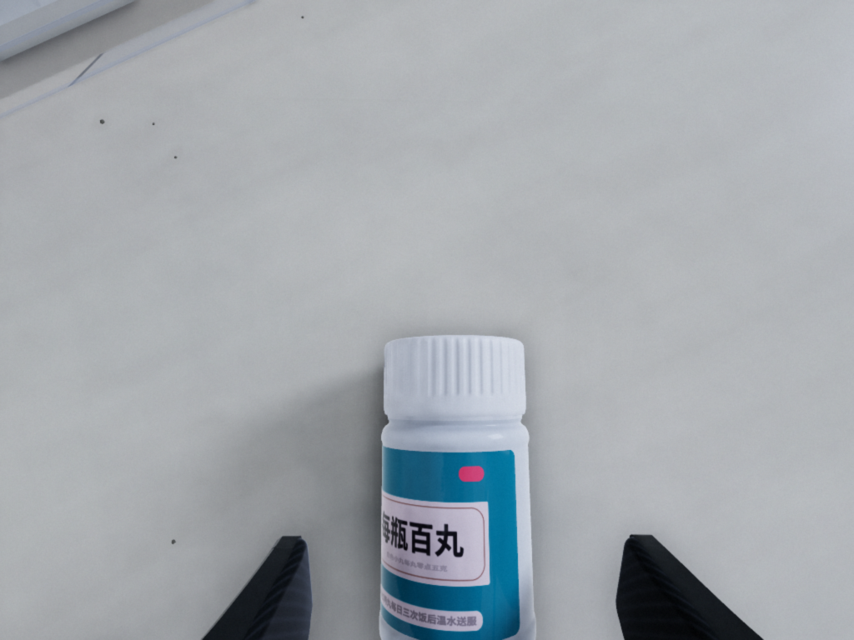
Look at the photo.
fingertips to the spot at [638, 31] along approach axis	10.0 centimetres
TCP delta to the spot at [776, 101]	10.3 centimetres to the right; 10.1 centimetres up; 8.7 centimetres forward
lateral move to align with the spot at [638, 31]	6.1 centimetres to the right
the spot at [139, 546] along-axis offset from the gripper tips	2.7 centimetres
